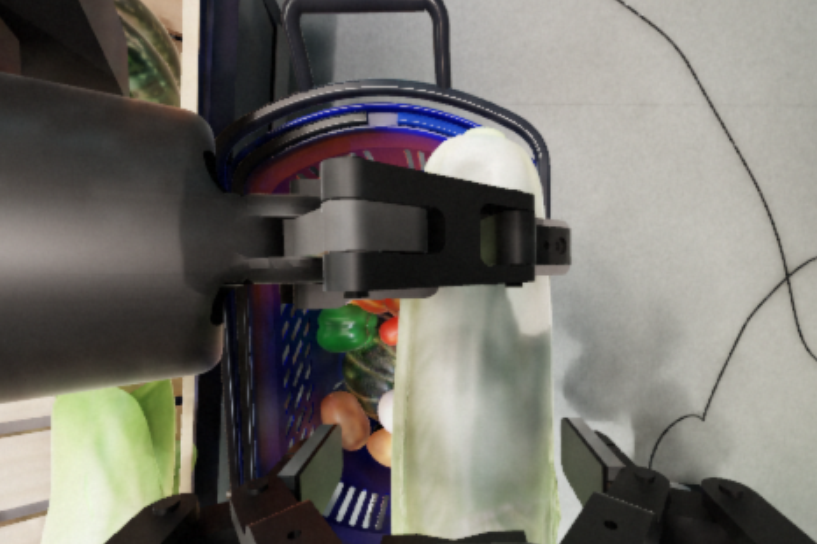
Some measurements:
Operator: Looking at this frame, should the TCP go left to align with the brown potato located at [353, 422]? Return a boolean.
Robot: True
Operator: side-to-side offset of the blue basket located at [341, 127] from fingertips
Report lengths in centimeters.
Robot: Left: 10.4 cm
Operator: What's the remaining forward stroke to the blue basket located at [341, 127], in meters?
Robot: 0.201 m
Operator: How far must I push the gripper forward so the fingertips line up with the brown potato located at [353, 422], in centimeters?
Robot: 33.4 cm
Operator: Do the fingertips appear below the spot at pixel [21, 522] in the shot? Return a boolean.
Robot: False
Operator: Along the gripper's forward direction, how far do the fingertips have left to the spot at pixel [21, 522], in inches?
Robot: 6.2 in
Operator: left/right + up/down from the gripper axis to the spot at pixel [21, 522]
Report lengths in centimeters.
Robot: Left: 36.5 cm, down: 14.5 cm
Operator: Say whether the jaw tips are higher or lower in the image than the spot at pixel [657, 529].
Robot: Higher
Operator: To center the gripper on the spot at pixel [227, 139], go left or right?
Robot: Left
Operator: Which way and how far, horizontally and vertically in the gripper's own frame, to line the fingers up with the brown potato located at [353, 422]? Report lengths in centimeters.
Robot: Left: 13.2 cm, down: 13.8 cm
